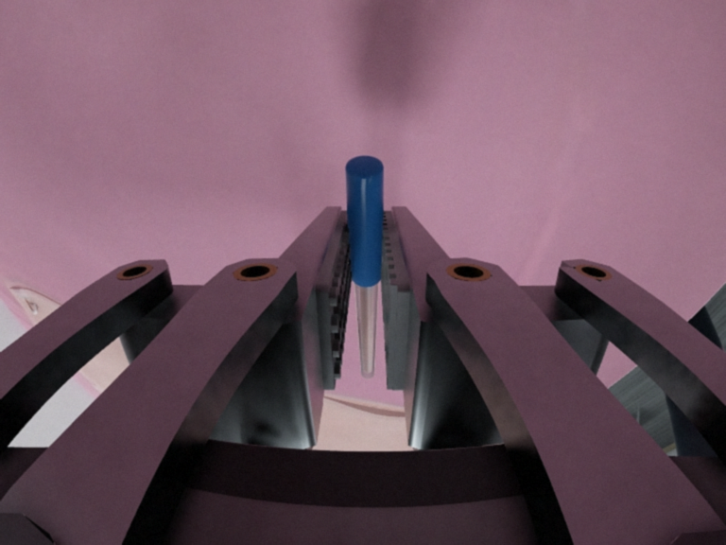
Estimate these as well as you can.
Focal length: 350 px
### Please verify whether the lens is less than 2 inches from the thermometer at <364, 178>.
No.

### Please verify whether the lens is less than 1 inch from the spot at pixel <599, 502>.
Yes.

### Please verify whether the lens is less than 3 inches from the spot at pixel <539, 318>.
Yes.

### Please verify whether the lens is less than 2.6 inches from the spot at pixel <560, 341>.
Yes.

### Please verify whether the lens is less than 30 inches from the spot at pixel <113, 358>.
Yes.

